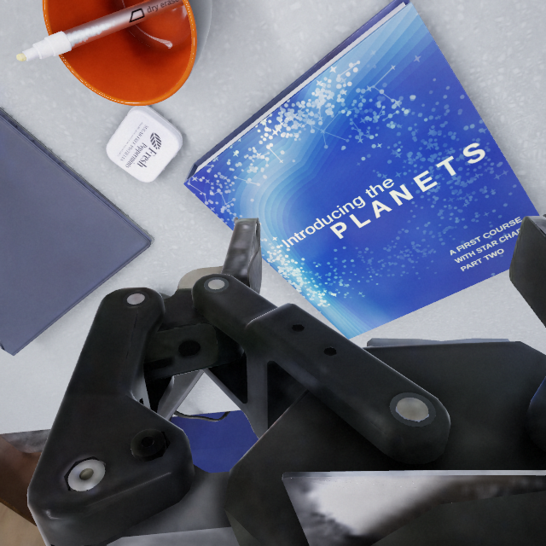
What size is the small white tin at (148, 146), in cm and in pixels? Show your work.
Actual size ≈ 4.8 cm
Opposite edges: (119, 125), (169, 161)
Size in pixels = √((169 − 119)² + (161 − 125)²) = 62 px
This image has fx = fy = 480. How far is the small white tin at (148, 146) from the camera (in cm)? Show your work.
Depth = focal length × actual size / size in pixels = 480 × 4.8 / 62 = 37.2 cm
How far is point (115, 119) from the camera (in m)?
0.402
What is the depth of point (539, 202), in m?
0.410
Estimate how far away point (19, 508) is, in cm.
154.0
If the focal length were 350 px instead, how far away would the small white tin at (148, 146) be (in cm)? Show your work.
Depth = focal length × actual size / size in pixels = 350 × 4.8 / 62 = 27.1 cm
